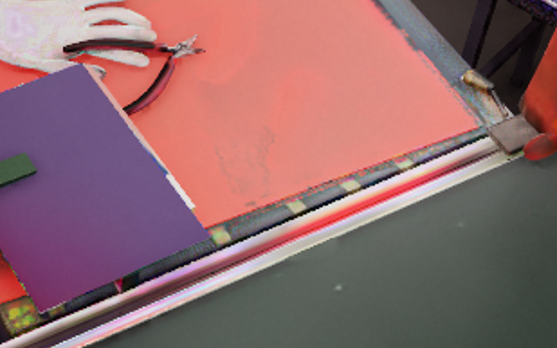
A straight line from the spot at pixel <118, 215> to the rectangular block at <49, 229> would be 0.06 metres long.
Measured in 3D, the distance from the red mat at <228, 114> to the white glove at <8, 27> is 0.25 metres.
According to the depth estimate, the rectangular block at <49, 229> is 1.17 metres from the camera.
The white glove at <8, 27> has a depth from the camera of 1.40 metres.
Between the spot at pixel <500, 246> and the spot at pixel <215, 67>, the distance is 0.34 metres.
